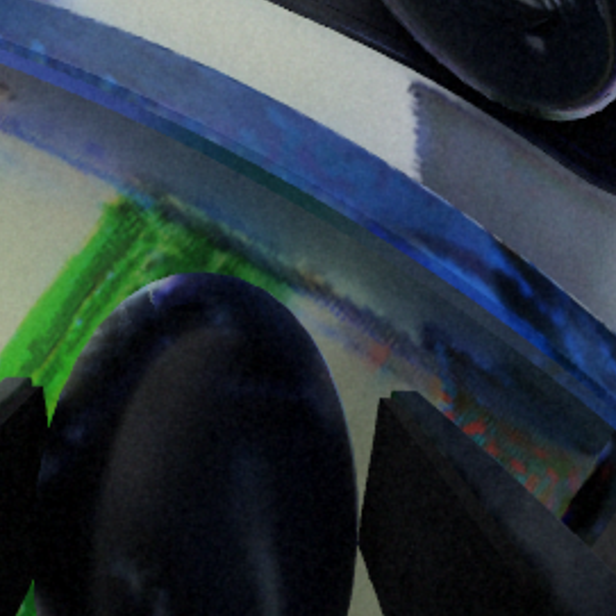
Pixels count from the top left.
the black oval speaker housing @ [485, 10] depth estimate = 13.9 cm
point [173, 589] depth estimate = 5.7 cm
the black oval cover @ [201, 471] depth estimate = 6.1 cm
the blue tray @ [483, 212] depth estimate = 13.9 cm
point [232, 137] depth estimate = 9.7 cm
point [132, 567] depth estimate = 5.7 cm
